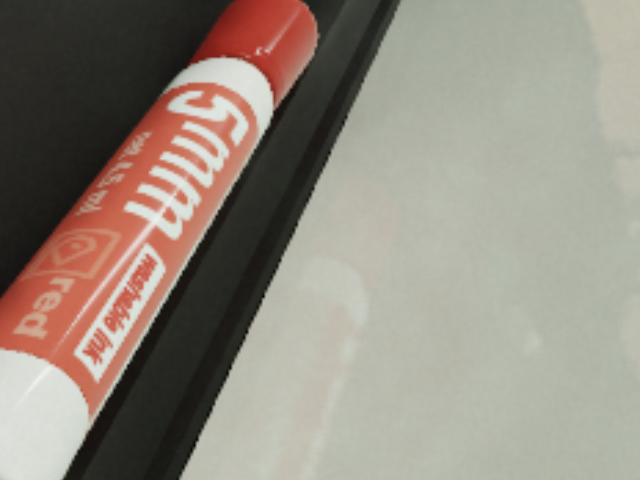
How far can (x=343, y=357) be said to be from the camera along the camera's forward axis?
156mm

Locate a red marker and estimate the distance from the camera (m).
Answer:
(122, 268), 0.146 m

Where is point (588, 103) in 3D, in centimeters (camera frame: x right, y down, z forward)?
(3.8, -1.9, 18.6)

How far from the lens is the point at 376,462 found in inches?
5.33

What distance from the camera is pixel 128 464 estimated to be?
147 millimetres

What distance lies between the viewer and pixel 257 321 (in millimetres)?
174

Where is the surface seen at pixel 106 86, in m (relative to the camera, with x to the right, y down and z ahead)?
(-0.031, -0.022, 0.189)

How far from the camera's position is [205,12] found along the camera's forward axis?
8.82 inches

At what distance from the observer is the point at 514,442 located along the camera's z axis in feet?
0.421

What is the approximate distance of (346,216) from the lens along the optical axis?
0.623 ft

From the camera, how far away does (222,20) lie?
0.208m
